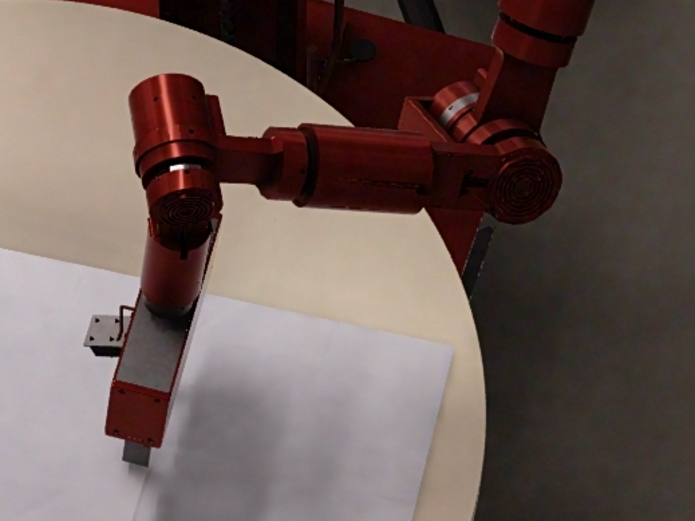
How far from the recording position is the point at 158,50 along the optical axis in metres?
2.422

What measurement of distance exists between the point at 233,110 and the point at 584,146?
0.905m

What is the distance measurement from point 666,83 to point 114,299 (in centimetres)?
115.4

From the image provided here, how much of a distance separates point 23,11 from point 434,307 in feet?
1.479

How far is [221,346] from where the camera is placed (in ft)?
7.426

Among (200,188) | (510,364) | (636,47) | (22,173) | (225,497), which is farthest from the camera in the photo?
(636,47)

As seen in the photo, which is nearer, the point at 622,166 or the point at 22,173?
the point at 22,173

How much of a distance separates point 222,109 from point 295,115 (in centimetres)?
6.1

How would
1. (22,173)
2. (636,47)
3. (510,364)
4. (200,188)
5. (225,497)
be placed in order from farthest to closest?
(636,47) → (510,364) → (22,173) → (225,497) → (200,188)

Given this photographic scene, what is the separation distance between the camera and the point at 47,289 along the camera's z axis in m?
2.287

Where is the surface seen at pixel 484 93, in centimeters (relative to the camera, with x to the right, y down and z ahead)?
(9.9, -12.2, 208.4)

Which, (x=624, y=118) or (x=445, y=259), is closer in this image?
(x=445, y=259)

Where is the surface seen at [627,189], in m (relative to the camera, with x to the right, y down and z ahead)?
(0.312, -0.079, 3.190)

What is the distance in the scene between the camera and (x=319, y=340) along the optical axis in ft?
7.442

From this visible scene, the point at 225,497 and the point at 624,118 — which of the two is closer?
the point at 225,497

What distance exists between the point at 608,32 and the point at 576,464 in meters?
0.571

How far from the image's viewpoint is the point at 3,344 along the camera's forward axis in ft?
7.408

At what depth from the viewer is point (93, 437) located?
2.216 m

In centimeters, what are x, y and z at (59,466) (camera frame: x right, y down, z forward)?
(-22.0, 15.8, 220.0)

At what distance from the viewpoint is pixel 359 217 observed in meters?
2.336

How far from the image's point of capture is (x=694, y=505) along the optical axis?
117.18 inches

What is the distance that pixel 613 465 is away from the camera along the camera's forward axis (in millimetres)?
3000

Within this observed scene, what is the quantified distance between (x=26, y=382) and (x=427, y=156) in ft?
1.366
